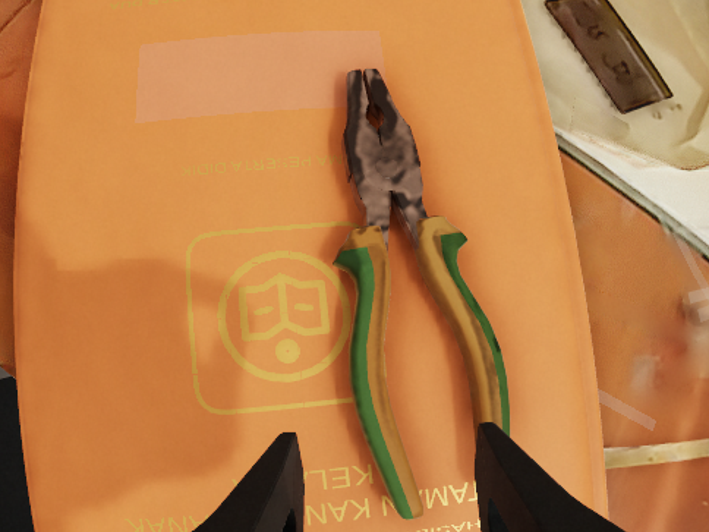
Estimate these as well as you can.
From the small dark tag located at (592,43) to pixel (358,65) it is 13.9 cm.
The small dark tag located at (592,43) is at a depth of 27.6 cm.
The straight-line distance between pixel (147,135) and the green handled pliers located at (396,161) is 10.3 cm.
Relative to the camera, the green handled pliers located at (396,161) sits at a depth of 21.6 cm.
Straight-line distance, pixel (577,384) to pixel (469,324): 6.3 cm.
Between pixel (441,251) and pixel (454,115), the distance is 6.9 cm.
